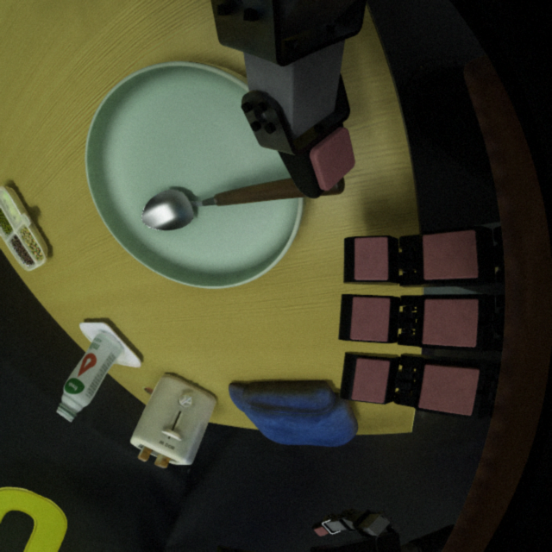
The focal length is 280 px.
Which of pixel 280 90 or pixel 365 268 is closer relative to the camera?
pixel 280 90

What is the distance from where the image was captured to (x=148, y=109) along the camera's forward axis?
0.19 meters

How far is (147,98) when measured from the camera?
0.596ft

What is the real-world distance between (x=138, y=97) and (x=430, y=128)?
1.288 feet

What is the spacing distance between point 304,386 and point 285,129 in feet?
1.26

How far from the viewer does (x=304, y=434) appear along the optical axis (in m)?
0.41

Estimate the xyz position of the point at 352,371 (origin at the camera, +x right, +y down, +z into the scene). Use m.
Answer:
(0.041, 0.051, 0.138)

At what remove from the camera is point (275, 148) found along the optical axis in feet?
0.31

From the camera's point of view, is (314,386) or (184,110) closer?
(184,110)

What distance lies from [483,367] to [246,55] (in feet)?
0.52

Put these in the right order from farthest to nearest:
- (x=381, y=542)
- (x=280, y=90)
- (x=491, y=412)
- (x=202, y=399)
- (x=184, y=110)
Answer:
(x=202, y=399) → (x=381, y=542) → (x=184, y=110) → (x=491, y=412) → (x=280, y=90)

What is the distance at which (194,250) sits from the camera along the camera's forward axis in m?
0.28

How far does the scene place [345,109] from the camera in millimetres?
95

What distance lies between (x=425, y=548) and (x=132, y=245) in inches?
23.24

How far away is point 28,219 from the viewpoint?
0.944 feet

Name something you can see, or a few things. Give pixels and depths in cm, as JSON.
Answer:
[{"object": "white square coaster", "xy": [89, 328], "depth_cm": 48.7}, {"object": "white divided tray", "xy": [28, 222], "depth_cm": 29.1}, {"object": "white toaster", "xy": [173, 430], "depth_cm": 44.0}, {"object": "spoon", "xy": [164, 209], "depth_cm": 25.1}, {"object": "blue folded towel", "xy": [274, 400], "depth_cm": 39.7}, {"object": "white drink bottle", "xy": [91, 362], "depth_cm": 42.6}]

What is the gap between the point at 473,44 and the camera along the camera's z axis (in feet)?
0.92

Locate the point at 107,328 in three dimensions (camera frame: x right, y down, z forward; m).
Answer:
(-0.322, 0.100, 0.453)
